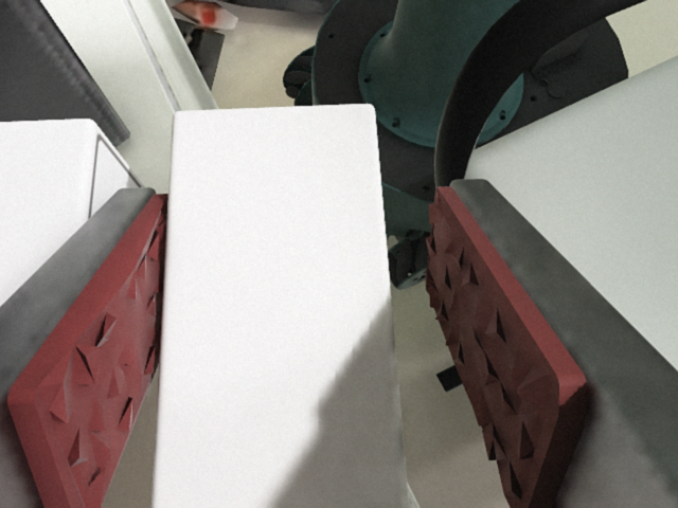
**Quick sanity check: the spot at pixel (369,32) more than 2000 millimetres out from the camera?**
nope

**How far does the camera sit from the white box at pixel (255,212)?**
63 millimetres

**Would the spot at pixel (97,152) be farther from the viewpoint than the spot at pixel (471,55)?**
nope

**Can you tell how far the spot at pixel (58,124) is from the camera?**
66 millimetres

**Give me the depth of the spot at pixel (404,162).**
741 millimetres

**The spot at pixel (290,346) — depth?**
58 millimetres

